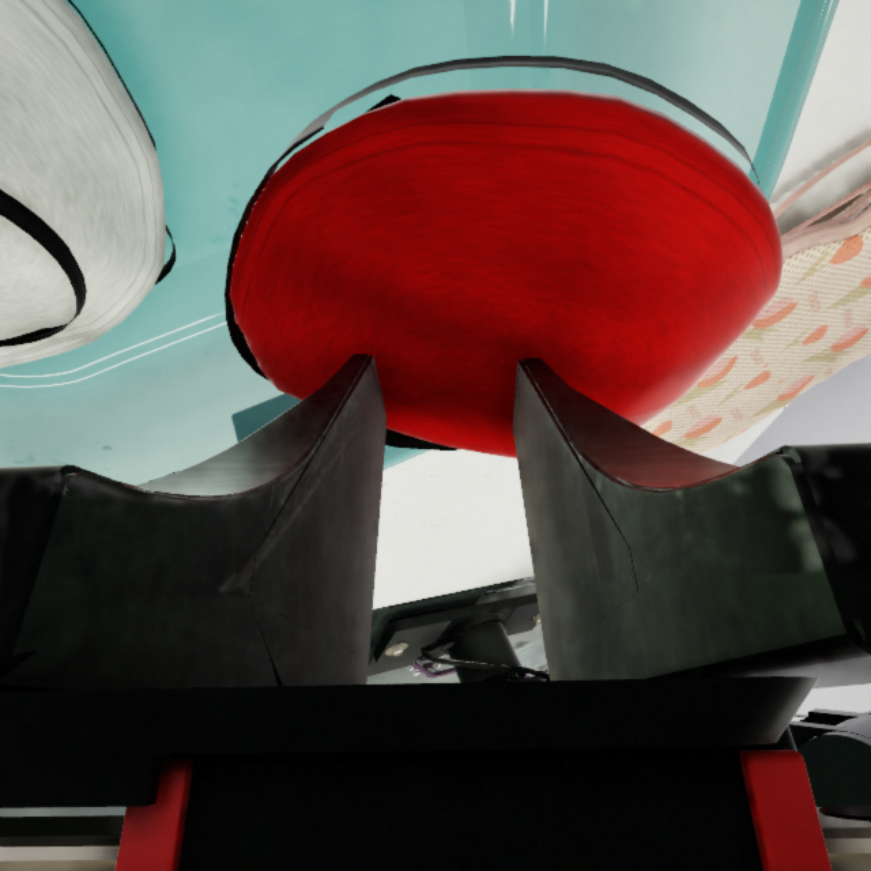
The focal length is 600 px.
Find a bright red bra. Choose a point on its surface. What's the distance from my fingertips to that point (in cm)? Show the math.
Where the fingertips would meet: pixel (437, 340), depth ≈ 14.0 cm
Bright red bra: pixel (651, 270), depth ≈ 10.6 cm
Forward = object depth - fingertip depth = 10.6 - 14.0 = -3.4 cm
Right of the fingertips ≈ 3.8 cm
Down from the fingertips ≈ -0.7 cm
Total distance = √(forward² + right² + down²) = √((-3.4)² + 3.8² + (-0.7)²) = 5.1 cm
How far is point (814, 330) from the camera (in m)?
0.415
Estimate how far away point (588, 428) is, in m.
0.087
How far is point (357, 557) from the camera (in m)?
0.111
